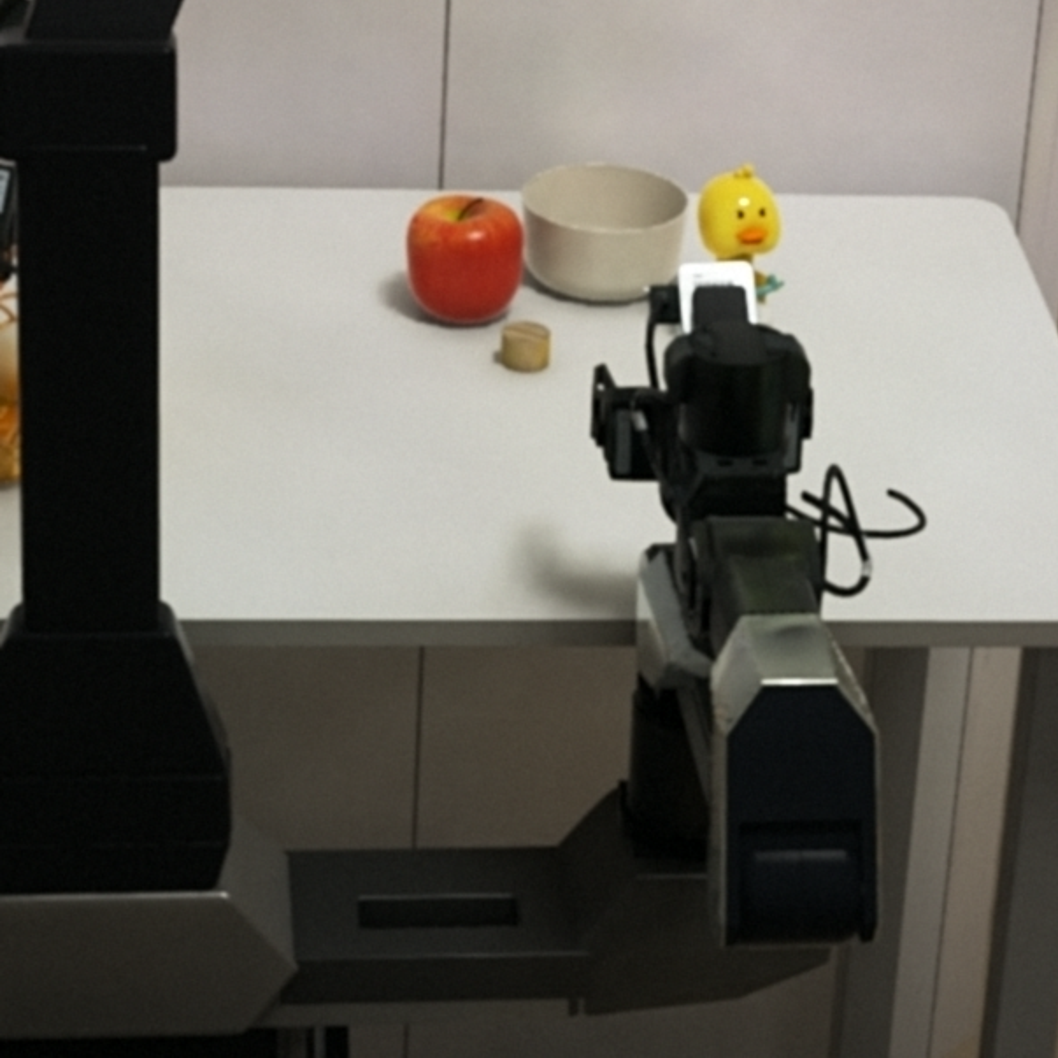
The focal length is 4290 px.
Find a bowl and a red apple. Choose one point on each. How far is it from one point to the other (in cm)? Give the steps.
Bowl: pixel (630, 221), depth ≈ 286.4 cm
Red apple: pixel (462, 285), depth ≈ 272.2 cm
Gap across the image ≈ 11.5 cm
Depth gap = 286.4 − 272.2 = 14.2 cm
Total distance = √(gap across the image² + depth gap²) = √(11.5² + 14.2²) = 18.3 cm
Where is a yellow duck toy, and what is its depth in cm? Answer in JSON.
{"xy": [743, 234], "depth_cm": 268.0}
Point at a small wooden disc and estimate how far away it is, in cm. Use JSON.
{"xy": [525, 341], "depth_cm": 268.4}
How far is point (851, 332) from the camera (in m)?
2.776
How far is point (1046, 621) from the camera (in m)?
2.445
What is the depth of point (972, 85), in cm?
294.9
